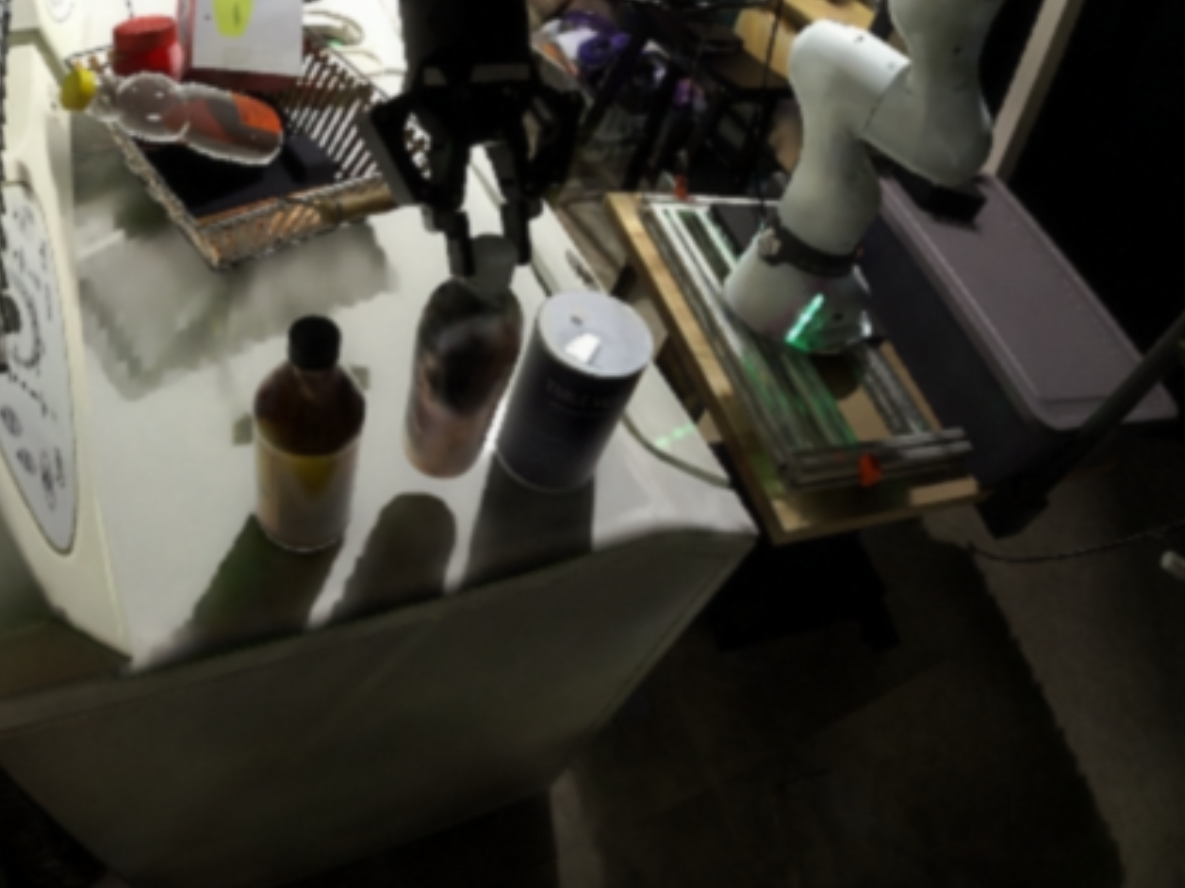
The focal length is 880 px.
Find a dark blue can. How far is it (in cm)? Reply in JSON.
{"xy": [586, 391], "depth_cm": 58.8}
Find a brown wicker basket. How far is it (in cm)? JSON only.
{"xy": [340, 210], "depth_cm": 60.1}
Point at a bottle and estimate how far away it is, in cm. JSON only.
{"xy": [309, 496], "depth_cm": 51.9}
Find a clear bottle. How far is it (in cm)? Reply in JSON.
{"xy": [241, 123], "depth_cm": 71.8}
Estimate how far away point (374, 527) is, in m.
0.605
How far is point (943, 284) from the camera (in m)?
1.145
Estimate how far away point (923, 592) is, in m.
1.991
